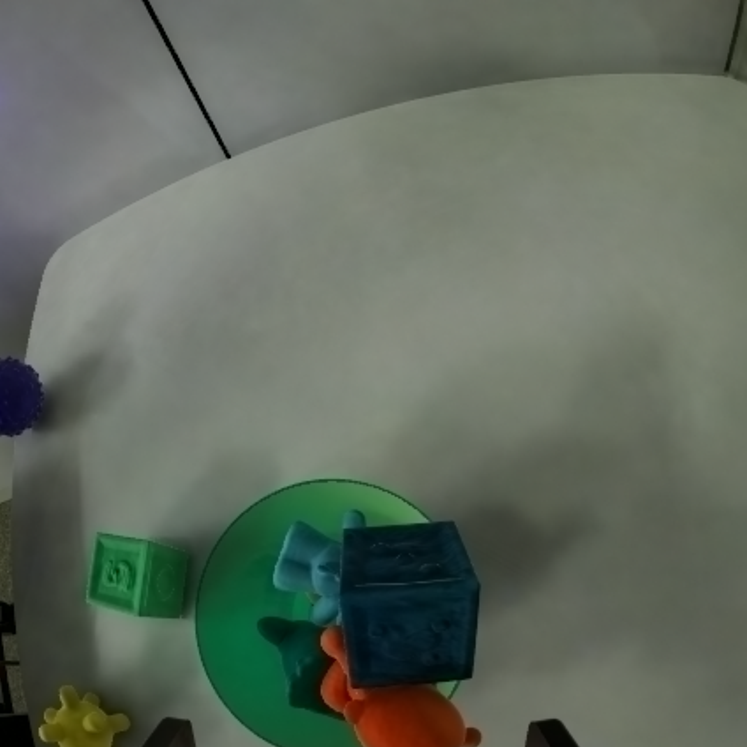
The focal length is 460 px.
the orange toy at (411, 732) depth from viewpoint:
15.5 centimeters
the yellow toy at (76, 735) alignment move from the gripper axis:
Left 21.4 centimeters; down 15.1 centimeters
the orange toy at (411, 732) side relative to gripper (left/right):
Right
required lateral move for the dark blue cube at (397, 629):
Right
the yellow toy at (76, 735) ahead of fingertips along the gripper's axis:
15.6 centimeters
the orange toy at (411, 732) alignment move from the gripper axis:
Right 1.9 centimeters; down 4.5 centimeters
